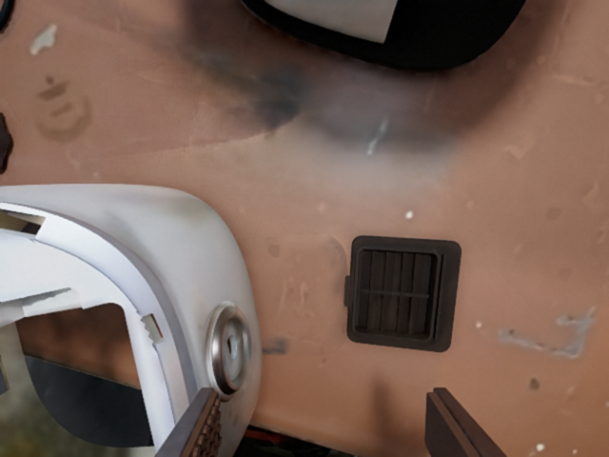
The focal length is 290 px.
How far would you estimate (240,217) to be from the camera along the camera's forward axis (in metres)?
0.211

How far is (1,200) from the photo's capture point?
0.113m

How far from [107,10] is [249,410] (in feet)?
0.976

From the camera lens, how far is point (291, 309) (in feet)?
0.700

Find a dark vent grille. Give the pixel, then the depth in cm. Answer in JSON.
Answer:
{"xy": [392, 312], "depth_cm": 20.3}

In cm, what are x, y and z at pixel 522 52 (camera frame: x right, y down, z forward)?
(13.6, -11.0, 17.9)

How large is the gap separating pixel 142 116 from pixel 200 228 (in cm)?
10.8

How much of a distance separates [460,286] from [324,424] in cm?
14.5

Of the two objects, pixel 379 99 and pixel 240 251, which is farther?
pixel 240 251

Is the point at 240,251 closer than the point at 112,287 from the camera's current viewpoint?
No

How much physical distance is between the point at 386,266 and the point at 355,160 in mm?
76

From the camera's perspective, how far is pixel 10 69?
0.725ft

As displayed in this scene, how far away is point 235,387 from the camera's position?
15.0cm

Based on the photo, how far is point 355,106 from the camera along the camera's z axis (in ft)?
0.637

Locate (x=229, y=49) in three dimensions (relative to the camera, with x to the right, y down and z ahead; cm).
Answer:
(-5.2, -12.5, 20.0)

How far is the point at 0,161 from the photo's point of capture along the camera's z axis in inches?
8.78

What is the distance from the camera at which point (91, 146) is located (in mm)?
219

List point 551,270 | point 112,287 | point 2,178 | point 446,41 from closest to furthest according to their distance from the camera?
point 112,287, point 446,41, point 551,270, point 2,178
